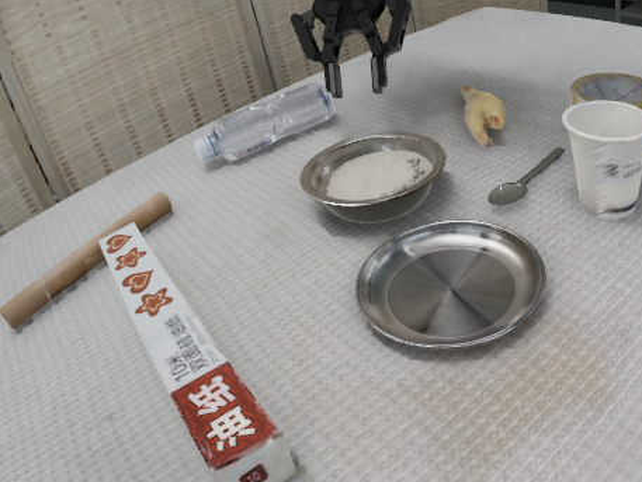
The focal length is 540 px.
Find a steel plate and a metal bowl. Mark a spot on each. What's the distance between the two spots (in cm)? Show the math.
Steel plate: at (417, 290), depth: about 40.0 cm
Metal bowl: at (350, 211), depth: about 46.5 cm
Offset across the image: about 7.9 cm
Depth offset = 46.5 - 40.0 = 6.5 cm
Straight-line distance = sqrt(offset across the image^2 + depth offset^2) = sqrt(7.9^2 + 6.5^2) = 10.2 cm
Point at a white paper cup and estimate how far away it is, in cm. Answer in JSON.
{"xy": [604, 145], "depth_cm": 37.2}
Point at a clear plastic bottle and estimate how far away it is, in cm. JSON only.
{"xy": [292, 107], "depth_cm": 65.4}
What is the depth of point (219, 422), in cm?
28.5
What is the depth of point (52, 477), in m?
0.318
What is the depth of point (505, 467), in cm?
26.8
